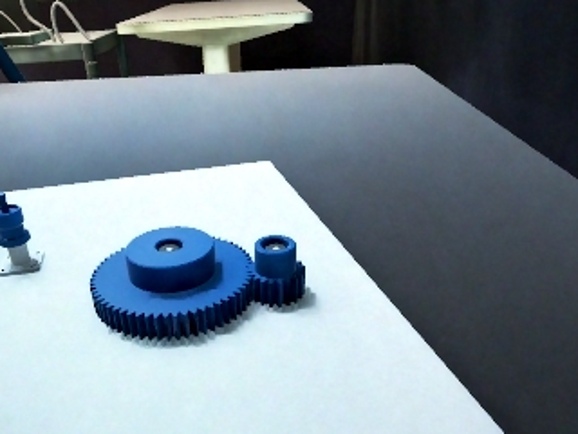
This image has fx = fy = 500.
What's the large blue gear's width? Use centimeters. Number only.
6.0
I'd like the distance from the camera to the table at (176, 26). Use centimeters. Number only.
153.3
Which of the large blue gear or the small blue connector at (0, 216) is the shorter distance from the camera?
large blue gear
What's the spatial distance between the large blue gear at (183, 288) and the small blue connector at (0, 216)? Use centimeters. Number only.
8.7
